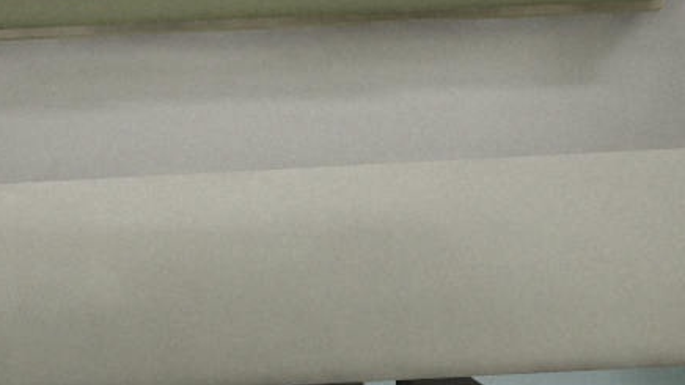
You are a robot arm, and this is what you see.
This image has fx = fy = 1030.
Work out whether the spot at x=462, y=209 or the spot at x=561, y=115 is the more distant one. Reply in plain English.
The spot at x=561, y=115, by depth.
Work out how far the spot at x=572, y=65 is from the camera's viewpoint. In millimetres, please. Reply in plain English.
186 mm.
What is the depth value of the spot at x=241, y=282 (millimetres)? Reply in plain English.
That's 71 mm.
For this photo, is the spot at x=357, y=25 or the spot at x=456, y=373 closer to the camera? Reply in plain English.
It looks like the spot at x=456, y=373 is nearer.
